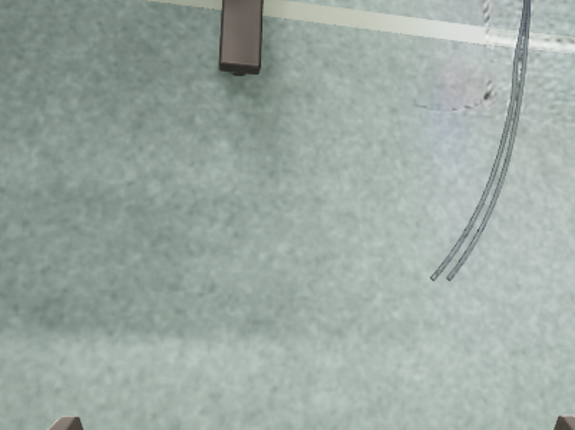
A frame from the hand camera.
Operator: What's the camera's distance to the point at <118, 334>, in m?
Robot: From the viewpoint of this photo, the point at <118, 334> is 0.779 meters away.
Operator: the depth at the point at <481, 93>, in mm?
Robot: The range from the camera to the point at <481, 93> is 937 millimeters.
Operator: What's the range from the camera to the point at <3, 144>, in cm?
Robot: The point at <3, 144> is at a depth of 81.4 centimeters.
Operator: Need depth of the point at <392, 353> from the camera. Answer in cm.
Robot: The depth of the point at <392, 353> is 82.3 centimeters.
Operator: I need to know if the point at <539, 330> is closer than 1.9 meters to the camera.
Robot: yes
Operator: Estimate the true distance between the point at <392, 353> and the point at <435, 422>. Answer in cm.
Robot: The segment joining the point at <392, 353> and the point at <435, 422> has a length of 10.8 centimeters.
